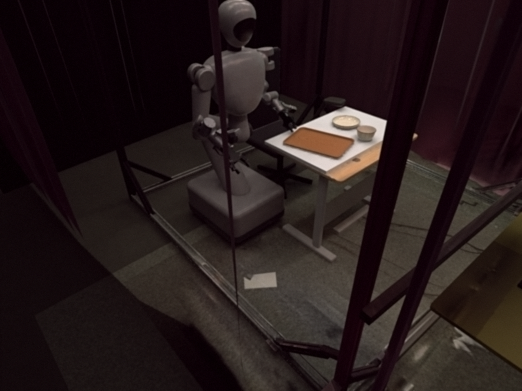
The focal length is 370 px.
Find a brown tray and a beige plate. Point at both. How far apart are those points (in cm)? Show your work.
Brown tray: pixel (320, 141), depth ≈ 224.7 cm
Beige plate: pixel (348, 122), depth ≈ 244.7 cm
Difference across the image ≈ 26.8 cm
Depth difference = 244.7 − 224.7 = 20.0 cm
Straight-line distance = √(difference across the image² + depth difference²) = √(26.8² + 20.0²) = 33.4 cm
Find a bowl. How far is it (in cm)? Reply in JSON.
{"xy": [368, 135], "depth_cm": 219.7}
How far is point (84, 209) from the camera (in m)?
2.779
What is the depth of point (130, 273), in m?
2.259
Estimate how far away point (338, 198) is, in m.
2.284
